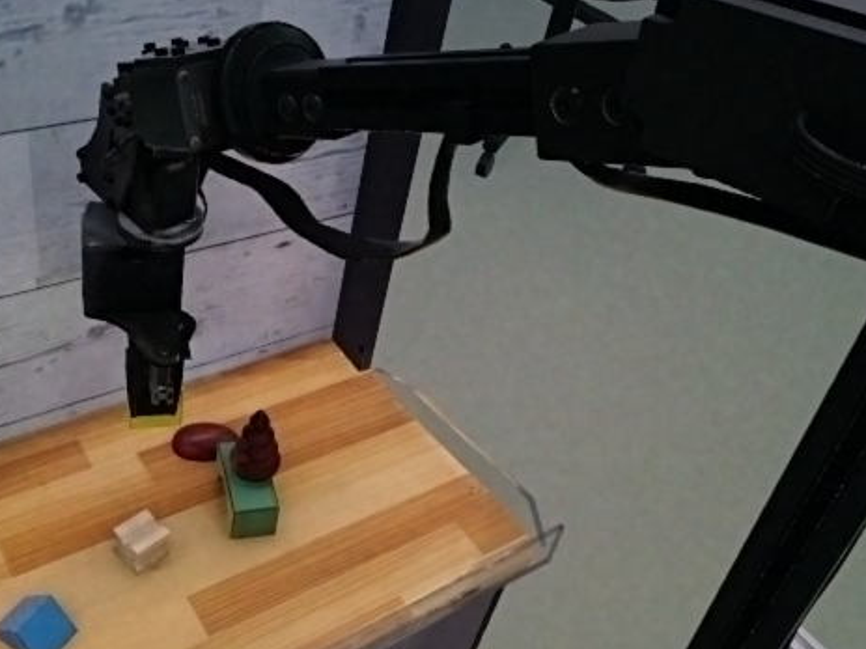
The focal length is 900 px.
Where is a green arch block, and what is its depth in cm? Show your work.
Position in the image: (247, 511)
Opposite edges: (226, 493), (272, 483)
Apparent size = √((272 - 226)² + (493 - 483)²) = 47 px
True size ≈ 3.0 cm
Distance = focal length · true size / apparent size = 900 · 3.0 / 47 = 57.4 cm
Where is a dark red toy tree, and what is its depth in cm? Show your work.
Position in the image: (258, 454)
Opposite edges: (244, 481), (271, 427)
Apparent size = √((271 - 244)² + (481 - 427)²) = 60 px
True size ≈ 4.0 cm
Distance = focal length · true size / apparent size = 900 · 4.0 / 60 = 60.0 cm
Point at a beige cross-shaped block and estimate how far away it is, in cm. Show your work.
Position in the image: (133, 541)
Opposite edges: (118, 557), (164, 526)
Apparent size = √((164 - 118)² + (557 - 526)²) = 55 px
True size ≈ 3.4 cm
Distance = focal length · true size / apparent size = 900 · 3.4 / 55 = 55.6 cm
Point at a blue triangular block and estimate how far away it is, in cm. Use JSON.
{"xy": [43, 621], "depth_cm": 50.3}
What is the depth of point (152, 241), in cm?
40.5
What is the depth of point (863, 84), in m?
0.136
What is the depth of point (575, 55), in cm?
21.1
